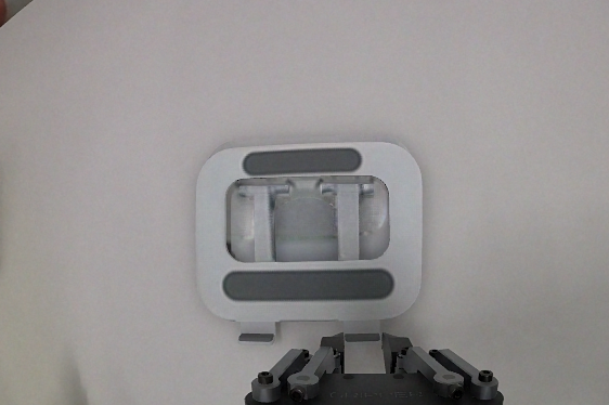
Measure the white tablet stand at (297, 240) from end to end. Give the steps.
Physical span ≈ 15.1 cm
Edges: (196, 240), (421, 240)
Span in the image = 421 - 196 = 225 px
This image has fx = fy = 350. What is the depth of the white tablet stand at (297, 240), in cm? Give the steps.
Distance from the camera = focal length · physical span / span in the image = 350 · 15.1 / 225 = 23.5 cm
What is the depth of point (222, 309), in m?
0.228
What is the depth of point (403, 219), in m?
0.228
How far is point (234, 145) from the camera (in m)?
0.234
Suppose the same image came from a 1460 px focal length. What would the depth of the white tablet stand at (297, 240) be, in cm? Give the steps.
Distance from the camera = focal length · physical span / span in the image = 1460 · 15.1 / 225 = 98.0 cm
